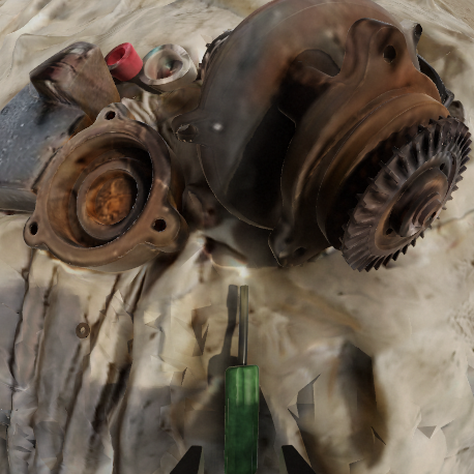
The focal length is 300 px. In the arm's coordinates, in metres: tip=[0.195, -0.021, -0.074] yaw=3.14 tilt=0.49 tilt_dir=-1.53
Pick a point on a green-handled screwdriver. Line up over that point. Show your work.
Green-handled screwdriver: pixel (245, 466)
Where the gripper would land: (241, 443)
Offset right in the picture ≈ 0.001 m
Offset up in the picture ≈ -0.011 m
Picture right, in the arm's axes = (cos(yaw), sin(yaw)) = (cos(3.14), sin(3.14)) = (-1.000, 0.002)
Picture up, in the arm's axes = (-sin(yaw), cos(yaw)) = (-0.002, -1.000)
Move = offset right × picture right + offset up × picture up = 0.001 × (-1.000, 0.002) + (-0.011) × (-0.002, -1.000) = (-0.001, 0.011) m
Goal = tip + move = (0.195, -0.021) + (-0.001, 0.011) = (0.194, -0.010) m
Distance to move = √((-0.001)² + 0.011²) = 0.011 m
Lined up before the move (within 0.02 m)? 0.011 < 0.02, so yes
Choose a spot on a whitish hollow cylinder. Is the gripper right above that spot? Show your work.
Whitish hollow cylinder: pixel (163, 72)
Where the gripper would land: (241, 443)
Offset right in the picture ≈ -0.061 m
Offset up in the picture ≈ 0.239 m
Picture right, in the arm's axes = (cos(yaw), sin(yaw)) = (cos(3.14), sin(3.14)) = (-1.000, 0.002)
Picture up, in the arm's axes = (-sin(yaw), cos(yaw)) = (-0.002, -1.000)
Move = offset right × picture right + offset up × picture up = -0.061 × (-1.000, 0.002) + 0.239 × (-0.002, -1.000) = (0.061, -0.239) m
Goal = tip + move = (0.195, -0.021) + (0.061, -0.239) = (0.256, -0.260) m
Distance to move = √(0.061² + (-0.239)²) = 0.247 m
Lined up (within 0.02 m)? 0.247 ≥ 0.02, so no
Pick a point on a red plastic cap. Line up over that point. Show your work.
Red plastic cap: pixel (125, 61)
Where the gripper would land: (241, 443)
Offset right in the picture ≈ -0.081 m
Offset up in the picture ≈ 0.223 m
Picture right, in the arm's axes = (cos(yaw), sin(yaw)) = (cos(3.14), sin(3.14)) = (-1.000, 0.002)
Picture up, in the arm's axes = (-sin(yaw), cos(yaw)) = (-0.002, -1.000)
Move = offset right × picture right + offset up × picture up = -0.081 × (-1.000, 0.002) + 0.223 × (-0.002, -1.000) = (0.081, -0.223) m
Goal = tip + move = (0.195, -0.021) + (0.081, -0.223) = (0.276, -0.244) m
Distance to move = √(0.081² + (-0.223)²) = 0.237 m
Lined up before the move (within 0.02 m)? 0.237 ≥ 0.02, so no
